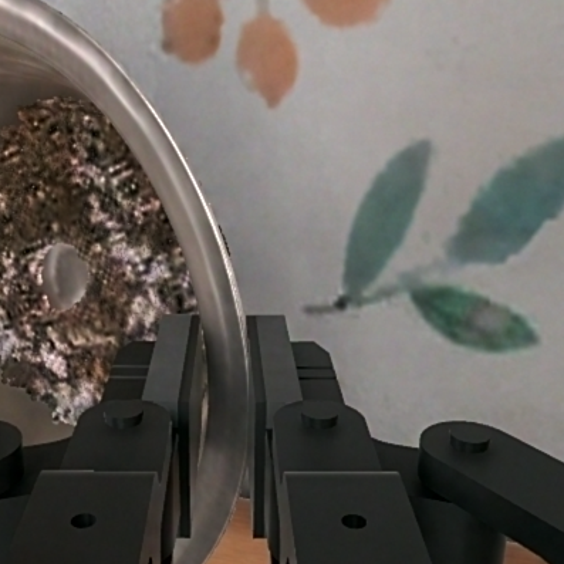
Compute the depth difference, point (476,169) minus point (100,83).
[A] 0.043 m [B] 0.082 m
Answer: [B]
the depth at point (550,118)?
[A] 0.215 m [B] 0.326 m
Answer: [A]
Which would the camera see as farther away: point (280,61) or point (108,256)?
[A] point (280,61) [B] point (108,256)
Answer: [A]
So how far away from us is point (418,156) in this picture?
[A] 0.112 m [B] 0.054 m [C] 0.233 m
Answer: [C]
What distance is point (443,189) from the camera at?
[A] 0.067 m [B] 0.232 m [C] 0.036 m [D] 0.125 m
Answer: [B]
